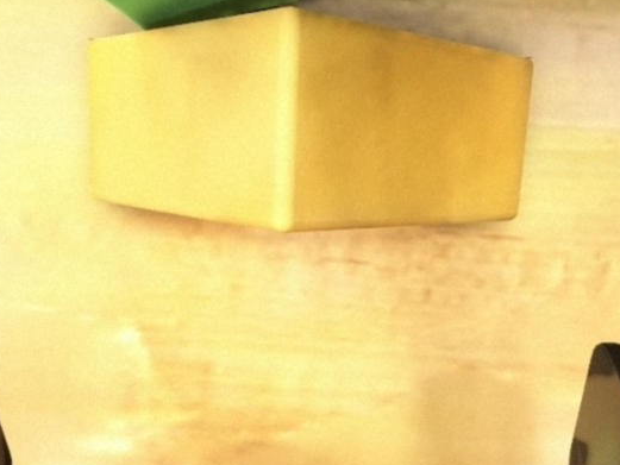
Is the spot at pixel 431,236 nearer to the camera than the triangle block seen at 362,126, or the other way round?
The triangle block seen at 362,126
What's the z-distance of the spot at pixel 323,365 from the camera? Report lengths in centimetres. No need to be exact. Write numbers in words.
Eighteen centimetres
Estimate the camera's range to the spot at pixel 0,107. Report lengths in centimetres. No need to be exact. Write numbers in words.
Eighteen centimetres
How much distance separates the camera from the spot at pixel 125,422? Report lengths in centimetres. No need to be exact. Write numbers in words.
Eighteen centimetres
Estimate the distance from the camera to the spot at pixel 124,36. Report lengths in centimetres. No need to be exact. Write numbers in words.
Sixteen centimetres
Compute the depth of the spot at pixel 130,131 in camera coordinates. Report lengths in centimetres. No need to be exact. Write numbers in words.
Sixteen centimetres
